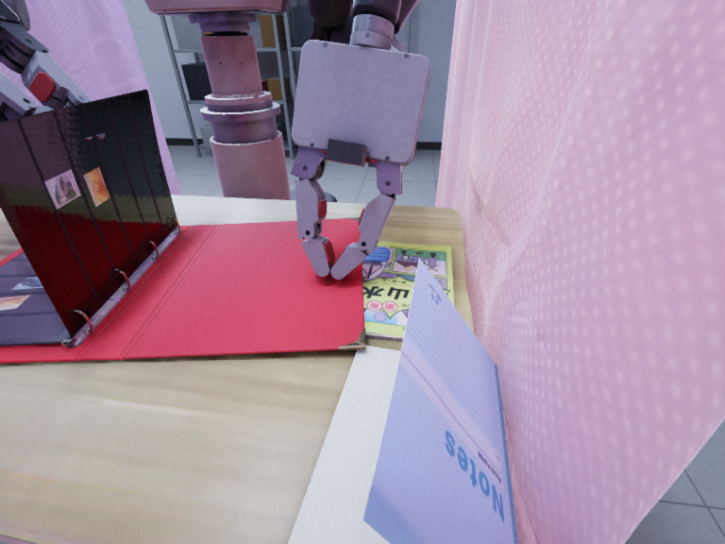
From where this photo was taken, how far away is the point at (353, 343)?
Measured from the camera, the point at (353, 343) is 14.6 in away.
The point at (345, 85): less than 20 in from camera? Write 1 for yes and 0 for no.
1
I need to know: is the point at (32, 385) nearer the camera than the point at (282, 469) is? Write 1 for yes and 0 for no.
0
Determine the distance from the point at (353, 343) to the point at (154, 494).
The direct distance between the point at (353, 343) and the point at (154, 494) works out to 7.9 in.
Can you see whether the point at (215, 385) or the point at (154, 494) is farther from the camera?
Of the point at (215, 385) and the point at (154, 494), the one farther from the camera is the point at (215, 385).
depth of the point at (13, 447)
From the lens, the point at (13, 447) is about 11.6 in away.
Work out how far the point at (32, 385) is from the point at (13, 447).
The distance from the point at (32, 385) to the point at (13, 447) is 2.8 in.
